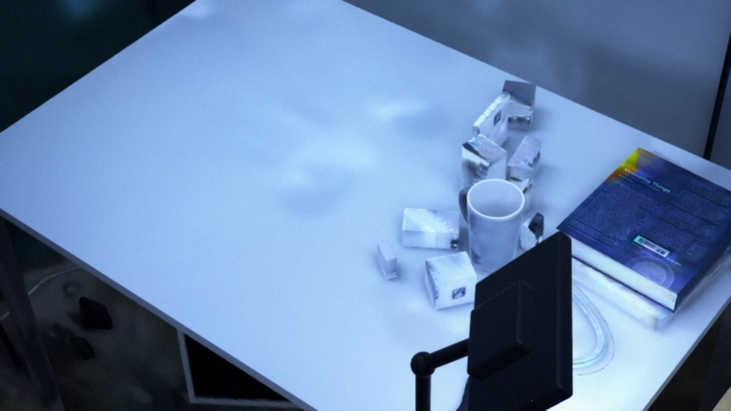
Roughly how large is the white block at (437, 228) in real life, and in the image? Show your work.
Actual size ≈ 9.0 cm
Edge pixels: (401, 227), (459, 230)
Apparent size = √((459 - 401)² + (230 - 227)²) = 58 px
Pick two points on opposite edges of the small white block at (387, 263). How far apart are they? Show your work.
Actual size ≈ 6.0 cm
Edge pixels: (387, 240), (387, 279)
Apparent size = 279 - 240 = 39 px
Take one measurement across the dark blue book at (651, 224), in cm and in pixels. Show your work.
Actual size ≈ 22.0 cm
Edge pixels: (592, 192), (719, 261)
Apparent size = √((719 - 592)² + (261 - 192)²) = 145 px
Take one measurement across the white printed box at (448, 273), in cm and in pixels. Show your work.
Actual size ≈ 7.7 cm
Edge pixels: (445, 255), (455, 305)
Apparent size = √((455 - 445)² + (305 - 255)²) = 51 px
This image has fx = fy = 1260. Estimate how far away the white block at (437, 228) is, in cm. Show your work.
Depth = focal length × actual size / apparent size = 1260 × 9.0 / 58 = 195.5 cm
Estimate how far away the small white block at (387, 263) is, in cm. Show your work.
Depth = focal length × actual size / apparent size = 1260 × 6.0 / 39 = 193.8 cm
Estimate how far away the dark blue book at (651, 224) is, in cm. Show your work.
Depth = focal length × actual size / apparent size = 1260 × 22.0 / 145 = 191.2 cm
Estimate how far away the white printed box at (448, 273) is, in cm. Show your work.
Depth = focal length × actual size / apparent size = 1260 × 7.7 / 51 = 190.2 cm
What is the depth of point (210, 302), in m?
1.927
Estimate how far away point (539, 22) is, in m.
2.724
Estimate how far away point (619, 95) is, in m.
2.696
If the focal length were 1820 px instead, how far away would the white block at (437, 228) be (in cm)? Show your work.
Depth = focal length × actual size / apparent size = 1820 × 9.0 / 58 = 282.4 cm
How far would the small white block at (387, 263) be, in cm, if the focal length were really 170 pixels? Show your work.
Depth = focal length × actual size / apparent size = 170 × 6.0 / 39 = 26.2 cm
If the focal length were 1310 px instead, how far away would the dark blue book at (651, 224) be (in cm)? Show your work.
Depth = focal length × actual size / apparent size = 1310 × 22.0 / 145 = 198.8 cm
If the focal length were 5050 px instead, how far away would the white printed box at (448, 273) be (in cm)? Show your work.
Depth = focal length × actual size / apparent size = 5050 × 7.7 / 51 = 762.5 cm
